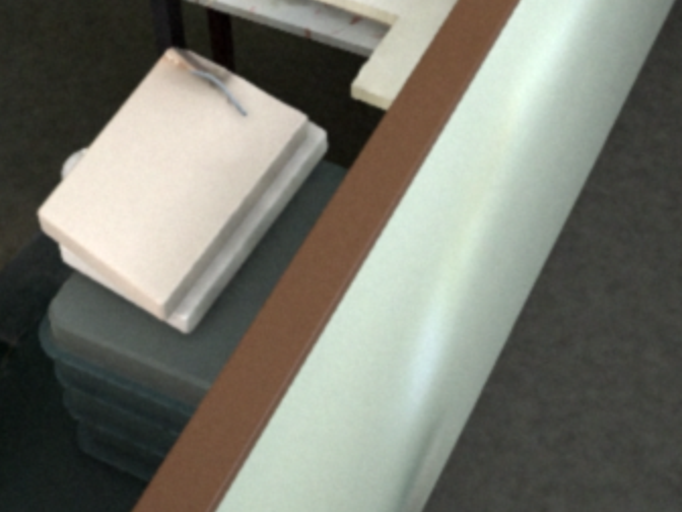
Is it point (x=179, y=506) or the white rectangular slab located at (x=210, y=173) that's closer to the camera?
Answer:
Point (x=179, y=506) is closest.
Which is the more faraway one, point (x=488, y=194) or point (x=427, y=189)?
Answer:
Farther: point (x=488, y=194)
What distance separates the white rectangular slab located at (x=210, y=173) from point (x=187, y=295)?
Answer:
The distance is about 0.6 ft.
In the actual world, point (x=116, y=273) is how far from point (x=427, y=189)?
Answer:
Roughly 1.3 ft.
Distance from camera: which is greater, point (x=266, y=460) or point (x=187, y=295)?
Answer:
Point (x=187, y=295) is further away.
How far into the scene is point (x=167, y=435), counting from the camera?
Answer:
The camera is 5.9 ft from point (x=167, y=435).
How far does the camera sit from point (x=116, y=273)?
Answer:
Estimated at 5.5 ft.
